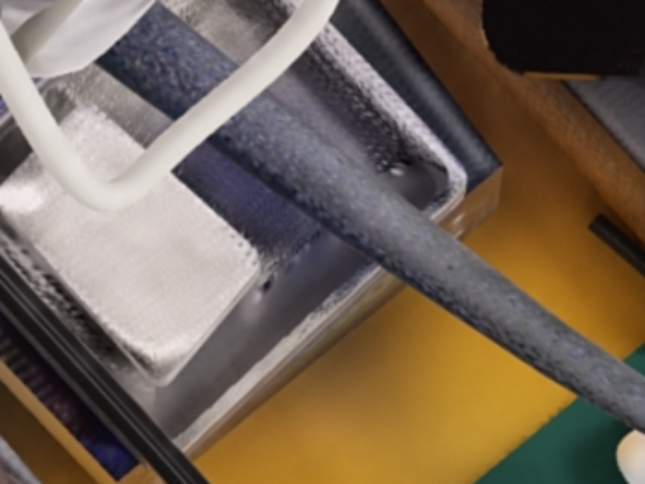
The additional distance from the camera to point column 187, row 263, beyond point column 34, row 21, is 25.7 centimeters.
The z-distance from the camera to point column 533, row 326 is 54.6 centimeters.
In this photo, of the dark grey cable located at column 379, row 228 and point column 621, row 207, the one closer to the camera is the dark grey cable located at column 379, row 228.
The distance from the camera to the white sponge located at column 185, row 270 is 63.1 centimeters.
